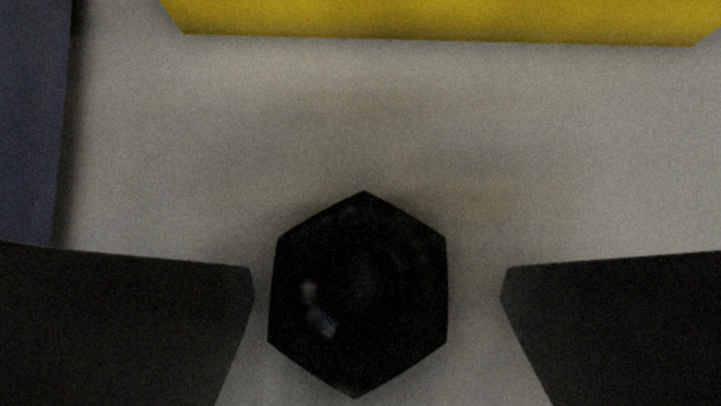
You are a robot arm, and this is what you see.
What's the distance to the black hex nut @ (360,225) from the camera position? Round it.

Approximately 9cm

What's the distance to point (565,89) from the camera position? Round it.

Approximately 13cm

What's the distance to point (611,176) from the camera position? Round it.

Approximately 12cm

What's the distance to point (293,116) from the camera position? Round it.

Approximately 12cm

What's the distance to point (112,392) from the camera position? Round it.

Approximately 5cm

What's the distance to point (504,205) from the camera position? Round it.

Approximately 12cm

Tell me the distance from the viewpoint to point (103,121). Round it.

Approximately 12cm

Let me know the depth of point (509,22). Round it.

Approximately 12cm

